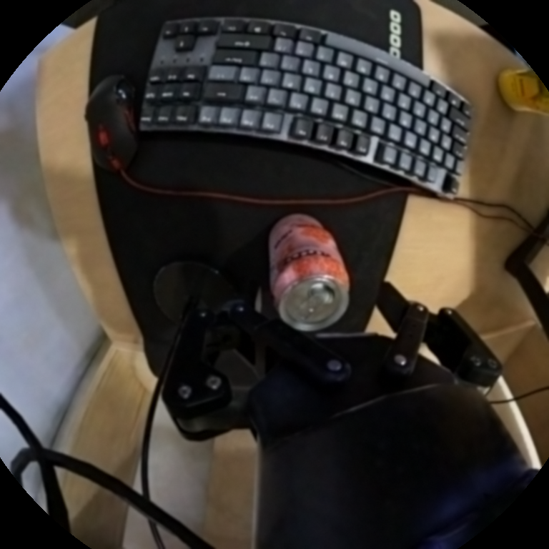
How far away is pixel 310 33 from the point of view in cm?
12.0

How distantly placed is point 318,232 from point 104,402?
48.4 centimetres

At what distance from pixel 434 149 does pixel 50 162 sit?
19.99 inches

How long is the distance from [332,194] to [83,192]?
33.6cm

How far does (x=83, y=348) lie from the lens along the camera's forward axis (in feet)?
1.93

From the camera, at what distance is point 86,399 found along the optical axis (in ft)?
0.88

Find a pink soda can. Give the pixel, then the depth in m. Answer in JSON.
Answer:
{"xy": [304, 251], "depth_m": 0.173}

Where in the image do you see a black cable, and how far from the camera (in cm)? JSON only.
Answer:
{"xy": [339, 164], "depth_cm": 21.2}

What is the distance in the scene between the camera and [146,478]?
11.2 centimetres

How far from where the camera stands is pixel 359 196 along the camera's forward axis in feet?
0.78

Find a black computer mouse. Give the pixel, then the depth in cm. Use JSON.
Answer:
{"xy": [112, 104], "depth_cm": 14.3}

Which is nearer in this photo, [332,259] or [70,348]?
[332,259]

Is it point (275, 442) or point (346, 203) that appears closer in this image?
point (275, 442)

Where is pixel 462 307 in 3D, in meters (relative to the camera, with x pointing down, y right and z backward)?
(0.064, 0.369, -0.337)

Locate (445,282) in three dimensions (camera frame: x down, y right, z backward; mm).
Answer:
(13, 285, -305)

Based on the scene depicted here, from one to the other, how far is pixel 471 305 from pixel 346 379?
0.46 m

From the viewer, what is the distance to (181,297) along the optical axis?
29.2 cm

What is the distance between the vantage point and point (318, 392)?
67 mm

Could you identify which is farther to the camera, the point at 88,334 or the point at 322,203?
the point at 88,334

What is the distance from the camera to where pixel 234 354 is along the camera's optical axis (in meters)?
0.37
